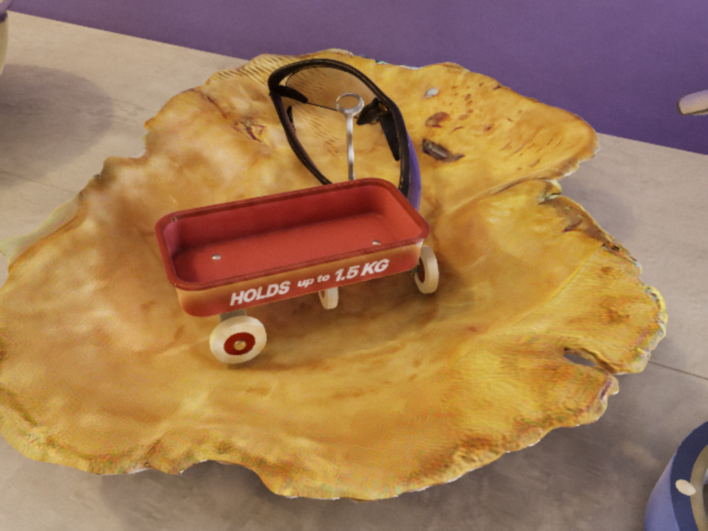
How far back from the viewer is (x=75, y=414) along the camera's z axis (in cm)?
18.1

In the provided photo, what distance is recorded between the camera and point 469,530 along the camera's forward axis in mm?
208

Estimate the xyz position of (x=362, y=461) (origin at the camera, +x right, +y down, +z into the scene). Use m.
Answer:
(0.002, 0.053, 0.170)

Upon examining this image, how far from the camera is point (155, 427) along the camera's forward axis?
0.185 m

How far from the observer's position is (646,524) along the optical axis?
209 mm

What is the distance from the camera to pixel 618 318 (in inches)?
8.61

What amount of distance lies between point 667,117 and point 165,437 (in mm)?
422

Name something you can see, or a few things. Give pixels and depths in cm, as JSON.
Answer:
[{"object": "black sunglasses", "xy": [303, 79], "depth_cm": 36.7}, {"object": "red toy wagon", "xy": [371, 215], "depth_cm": 28.1}]

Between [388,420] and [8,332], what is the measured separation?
12.7 centimetres

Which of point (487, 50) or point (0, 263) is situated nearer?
point (0, 263)

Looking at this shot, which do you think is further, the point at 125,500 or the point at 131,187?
the point at 131,187

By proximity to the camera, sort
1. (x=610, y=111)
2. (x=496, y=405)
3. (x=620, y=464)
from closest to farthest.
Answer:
(x=496, y=405)
(x=620, y=464)
(x=610, y=111)

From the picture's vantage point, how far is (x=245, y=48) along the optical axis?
1.776ft

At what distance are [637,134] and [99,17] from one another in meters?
0.472

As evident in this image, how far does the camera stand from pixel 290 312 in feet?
0.888

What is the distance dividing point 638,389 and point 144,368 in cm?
19.5

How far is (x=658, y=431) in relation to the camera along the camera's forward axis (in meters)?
0.244

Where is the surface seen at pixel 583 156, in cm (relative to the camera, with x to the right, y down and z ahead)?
(11.2, -5.3, 31.0)
